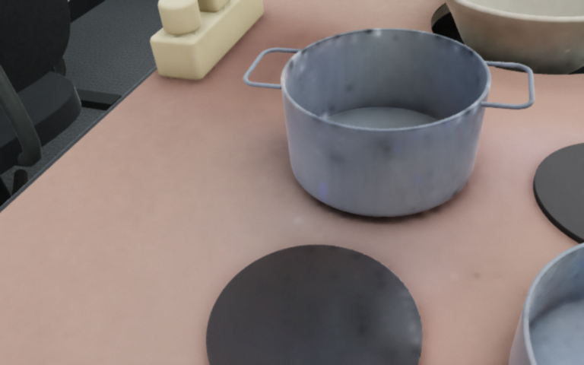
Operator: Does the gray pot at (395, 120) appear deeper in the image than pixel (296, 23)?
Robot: No
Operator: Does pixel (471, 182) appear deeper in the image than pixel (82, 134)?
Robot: No
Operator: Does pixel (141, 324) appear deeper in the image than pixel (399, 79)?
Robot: No
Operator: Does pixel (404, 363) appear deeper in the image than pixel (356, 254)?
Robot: No
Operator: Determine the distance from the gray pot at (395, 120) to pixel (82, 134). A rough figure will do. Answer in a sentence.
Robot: My estimate is 11 inches.
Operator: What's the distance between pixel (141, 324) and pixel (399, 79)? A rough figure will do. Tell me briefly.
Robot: Around 9 inches.
